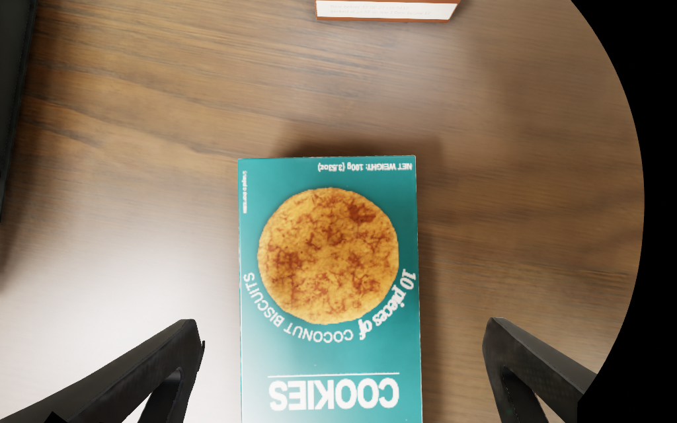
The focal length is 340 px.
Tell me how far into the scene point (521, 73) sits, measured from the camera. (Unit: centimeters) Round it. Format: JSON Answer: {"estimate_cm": 19}
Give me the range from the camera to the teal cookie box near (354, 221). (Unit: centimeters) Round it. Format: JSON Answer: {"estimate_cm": 14}
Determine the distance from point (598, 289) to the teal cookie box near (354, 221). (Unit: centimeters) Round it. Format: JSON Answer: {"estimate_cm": 15}
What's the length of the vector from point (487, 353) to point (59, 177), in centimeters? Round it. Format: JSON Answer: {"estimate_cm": 22}
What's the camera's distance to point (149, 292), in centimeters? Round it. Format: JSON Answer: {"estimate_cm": 18}
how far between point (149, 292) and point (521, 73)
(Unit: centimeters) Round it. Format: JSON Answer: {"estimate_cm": 24}
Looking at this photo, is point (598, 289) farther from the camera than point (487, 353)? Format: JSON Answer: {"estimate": true}
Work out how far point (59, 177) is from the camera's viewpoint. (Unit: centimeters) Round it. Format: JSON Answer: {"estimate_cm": 18}
